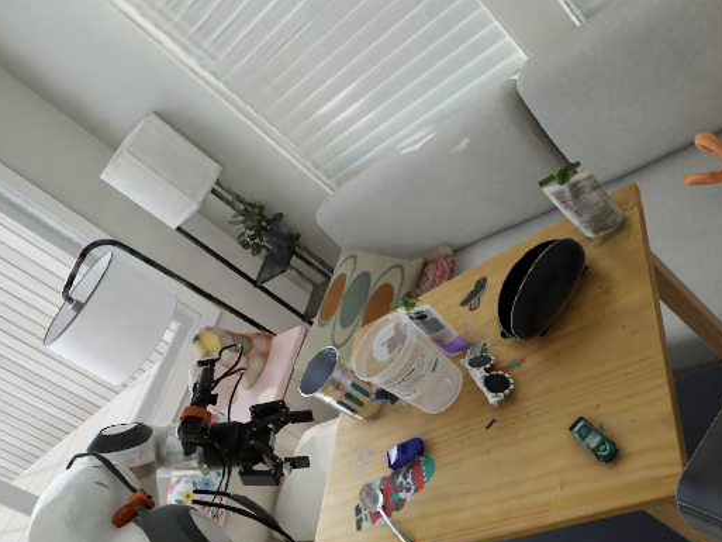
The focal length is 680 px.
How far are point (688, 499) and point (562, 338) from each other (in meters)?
0.713

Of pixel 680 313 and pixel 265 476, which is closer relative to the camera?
pixel 265 476

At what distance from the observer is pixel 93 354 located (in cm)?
213.0

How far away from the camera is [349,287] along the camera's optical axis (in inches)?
89.17

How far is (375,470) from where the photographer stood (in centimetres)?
107.4

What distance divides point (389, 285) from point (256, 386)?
66.1 centimetres

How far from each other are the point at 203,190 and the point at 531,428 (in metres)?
1.913

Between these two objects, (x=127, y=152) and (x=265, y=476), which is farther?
(x=127, y=152)

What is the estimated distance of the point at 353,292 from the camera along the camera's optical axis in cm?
224.8

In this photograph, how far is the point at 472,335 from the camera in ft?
3.594

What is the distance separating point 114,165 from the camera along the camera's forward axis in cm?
245.4

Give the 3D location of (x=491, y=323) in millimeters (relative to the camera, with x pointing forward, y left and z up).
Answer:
(1078, -207, -83)

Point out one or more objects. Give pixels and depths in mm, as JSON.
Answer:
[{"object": "plastic cup", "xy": [428, 377], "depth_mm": 996}, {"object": "silver cup", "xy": [344, 387], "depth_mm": 1120}, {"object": "black oval case", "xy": [524, 304], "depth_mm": 938}, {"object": "shelf lamp", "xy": [168, 183], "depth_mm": 2460}, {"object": "arc lamp", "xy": [96, 330], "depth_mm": 2095}]

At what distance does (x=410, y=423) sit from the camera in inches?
42.53

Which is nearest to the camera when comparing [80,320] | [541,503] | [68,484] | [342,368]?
[68,484]

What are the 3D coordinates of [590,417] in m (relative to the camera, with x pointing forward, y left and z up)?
(0.828, -0.282, -0.180)

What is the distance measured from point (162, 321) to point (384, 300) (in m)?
0.718

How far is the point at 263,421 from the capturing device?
1073mm
